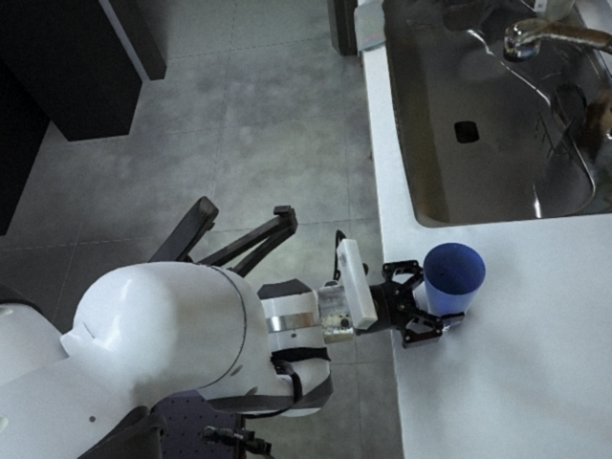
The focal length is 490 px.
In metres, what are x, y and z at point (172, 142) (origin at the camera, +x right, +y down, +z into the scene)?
(-0.649, -0.421, 2.399)

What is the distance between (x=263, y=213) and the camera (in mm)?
2081

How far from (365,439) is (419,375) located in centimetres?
86.6

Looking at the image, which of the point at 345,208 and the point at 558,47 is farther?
the point at 345,208

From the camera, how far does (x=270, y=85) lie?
251.7 centimetres

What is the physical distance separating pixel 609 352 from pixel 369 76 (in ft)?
2.509

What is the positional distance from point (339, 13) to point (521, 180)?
1.499 m

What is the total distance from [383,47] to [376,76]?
10.9 cm

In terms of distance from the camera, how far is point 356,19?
131.5 cm

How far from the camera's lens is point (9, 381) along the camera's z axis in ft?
0.977

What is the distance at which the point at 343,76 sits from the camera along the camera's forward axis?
8.106ft

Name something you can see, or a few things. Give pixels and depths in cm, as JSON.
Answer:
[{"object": "blue cup", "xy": [457, 291], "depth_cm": 82.2}, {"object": "grey cloth", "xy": [376, 22], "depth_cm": 127.6}, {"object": "faucet", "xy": [534, 30], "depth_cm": 82.5}]

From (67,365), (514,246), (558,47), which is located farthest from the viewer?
(558,47)

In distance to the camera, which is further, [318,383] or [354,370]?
[354,370]

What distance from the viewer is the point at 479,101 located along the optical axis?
4.502 feet

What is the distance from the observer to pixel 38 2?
1.875m

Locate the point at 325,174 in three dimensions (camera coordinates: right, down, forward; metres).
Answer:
(0.085, -0.239, 2.145)

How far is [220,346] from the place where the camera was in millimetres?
392
